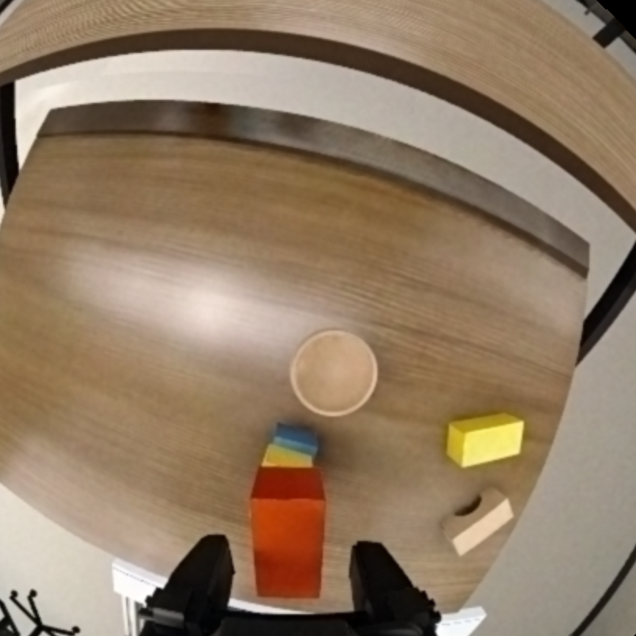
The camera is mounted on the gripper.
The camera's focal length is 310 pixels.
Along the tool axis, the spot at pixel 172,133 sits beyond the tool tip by 0.116 m.
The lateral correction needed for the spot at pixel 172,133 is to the left.
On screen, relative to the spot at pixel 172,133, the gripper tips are lower.
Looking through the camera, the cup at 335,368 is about 0.198 m away.
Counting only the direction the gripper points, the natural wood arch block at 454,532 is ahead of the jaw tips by 0.090 m.
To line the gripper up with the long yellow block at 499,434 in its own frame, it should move 0.160 m to the right and 0.015 m up.
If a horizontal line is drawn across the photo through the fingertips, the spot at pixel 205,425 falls above it.
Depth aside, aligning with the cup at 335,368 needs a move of 0.027 m to the right and 0.070 m up.
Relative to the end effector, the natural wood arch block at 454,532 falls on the right.
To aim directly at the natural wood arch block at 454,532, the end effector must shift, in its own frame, down.
